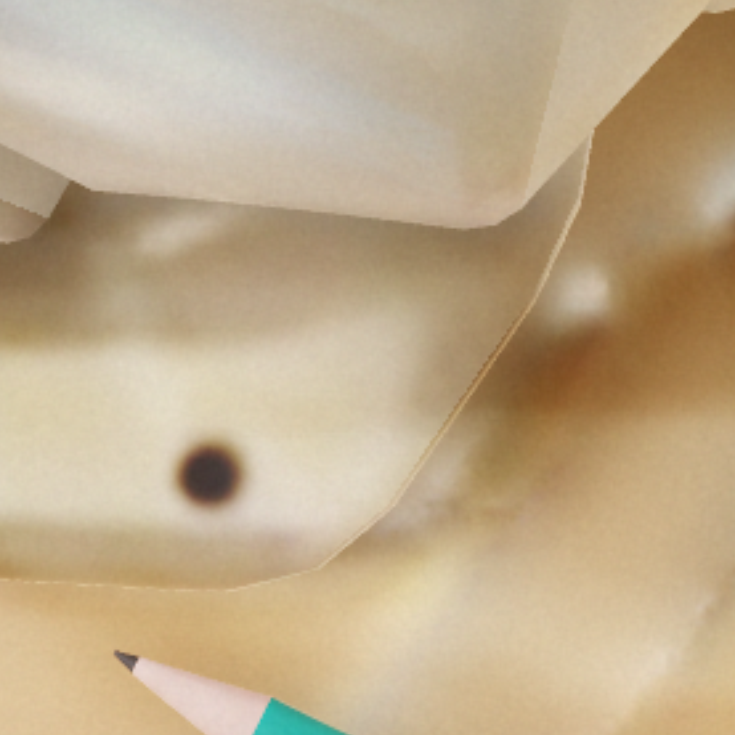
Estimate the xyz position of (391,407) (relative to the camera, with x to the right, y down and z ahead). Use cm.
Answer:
(0.2, 0.3, 7.2)

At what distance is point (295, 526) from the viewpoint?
0.073m

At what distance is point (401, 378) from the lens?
2.85 inches

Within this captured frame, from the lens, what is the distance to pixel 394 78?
0.037 m

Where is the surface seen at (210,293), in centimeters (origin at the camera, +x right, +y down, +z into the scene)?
(-1.4, -0.7, 7.5)

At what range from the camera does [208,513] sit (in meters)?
0.074

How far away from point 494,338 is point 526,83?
0.036 meters

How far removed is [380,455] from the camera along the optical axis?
73 mm

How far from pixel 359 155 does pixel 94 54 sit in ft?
0.062

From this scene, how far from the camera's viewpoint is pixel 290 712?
0.087 meters

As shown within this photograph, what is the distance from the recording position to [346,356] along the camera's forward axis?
0.240 ft

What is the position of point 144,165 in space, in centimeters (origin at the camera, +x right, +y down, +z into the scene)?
(-1.7, -1.5, 6.3)

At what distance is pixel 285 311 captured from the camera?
7.4 cm

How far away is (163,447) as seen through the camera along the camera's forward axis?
7.5 cm

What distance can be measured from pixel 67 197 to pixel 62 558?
33mm
